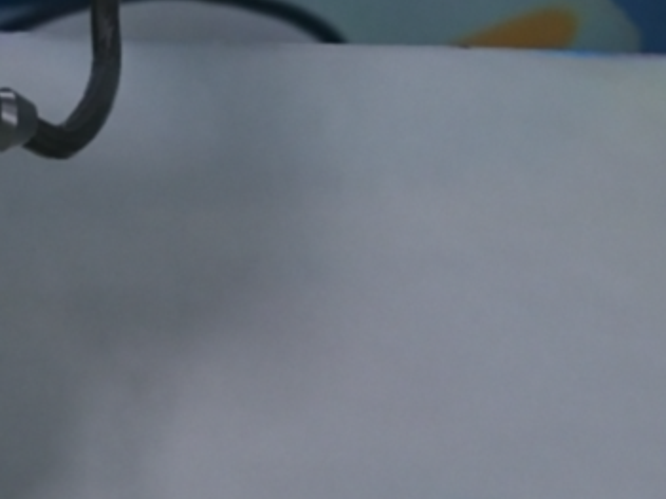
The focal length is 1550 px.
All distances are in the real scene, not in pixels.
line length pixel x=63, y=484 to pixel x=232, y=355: 5.3cm
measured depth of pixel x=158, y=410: 32.1cm
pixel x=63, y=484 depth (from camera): 30.1cm
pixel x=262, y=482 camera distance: 31.0cm
